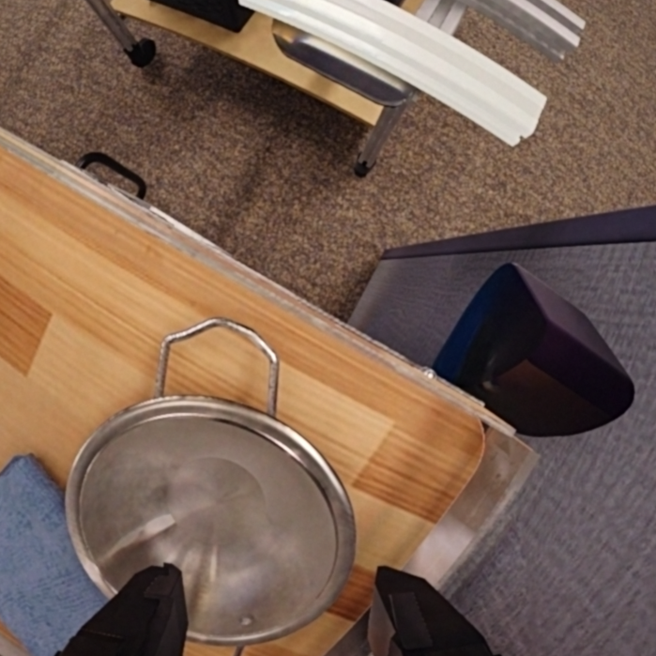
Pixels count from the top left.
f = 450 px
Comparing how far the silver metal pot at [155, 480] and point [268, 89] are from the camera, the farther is point [268, 89].
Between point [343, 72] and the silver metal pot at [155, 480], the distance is 17.8 centimeters.
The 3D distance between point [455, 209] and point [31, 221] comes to 63.7 centimeters.
